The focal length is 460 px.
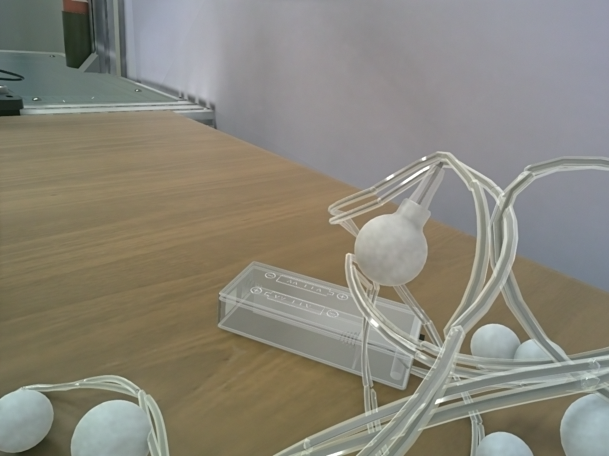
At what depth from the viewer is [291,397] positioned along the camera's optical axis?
6.14 inches

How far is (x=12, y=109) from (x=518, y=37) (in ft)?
1.521

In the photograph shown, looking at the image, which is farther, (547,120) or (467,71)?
(467,71)

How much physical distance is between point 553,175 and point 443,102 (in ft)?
0.334

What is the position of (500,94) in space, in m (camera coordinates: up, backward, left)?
(0.097, -0.333, -0.143)

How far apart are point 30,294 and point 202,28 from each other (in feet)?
1.606

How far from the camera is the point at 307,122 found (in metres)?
0.485

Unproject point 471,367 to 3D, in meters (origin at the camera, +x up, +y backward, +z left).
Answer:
(-0.055, -0.181, -0.066)

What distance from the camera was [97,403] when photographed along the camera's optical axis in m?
0.144

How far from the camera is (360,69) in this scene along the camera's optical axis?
0.420 m

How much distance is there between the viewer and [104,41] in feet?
2.510

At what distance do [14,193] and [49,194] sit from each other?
2.0 cm

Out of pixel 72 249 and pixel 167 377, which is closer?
pixel 167 377

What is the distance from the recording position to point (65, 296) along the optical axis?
19.4 centimetres

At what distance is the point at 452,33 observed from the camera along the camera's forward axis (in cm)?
35.0

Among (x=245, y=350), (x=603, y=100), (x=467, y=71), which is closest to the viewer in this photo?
(x=245, y=350)

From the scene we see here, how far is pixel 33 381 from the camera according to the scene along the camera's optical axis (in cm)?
15.0

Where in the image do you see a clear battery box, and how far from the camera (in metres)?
[307, 325], 0.168 metres
